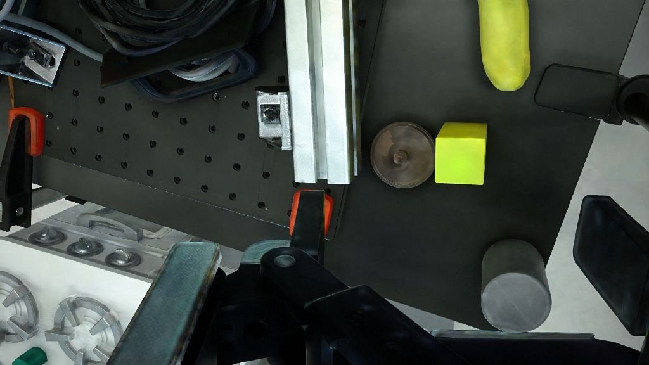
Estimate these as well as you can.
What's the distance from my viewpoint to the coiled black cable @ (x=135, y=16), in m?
0.391m
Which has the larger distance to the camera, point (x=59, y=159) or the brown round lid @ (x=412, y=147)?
point (x=59, y=159)
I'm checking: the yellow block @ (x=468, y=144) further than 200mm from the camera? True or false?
true
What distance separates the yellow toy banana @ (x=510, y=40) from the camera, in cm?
34.4cm
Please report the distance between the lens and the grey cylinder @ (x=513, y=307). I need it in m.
0.358m
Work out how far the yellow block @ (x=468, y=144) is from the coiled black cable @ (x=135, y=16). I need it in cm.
24.5cm
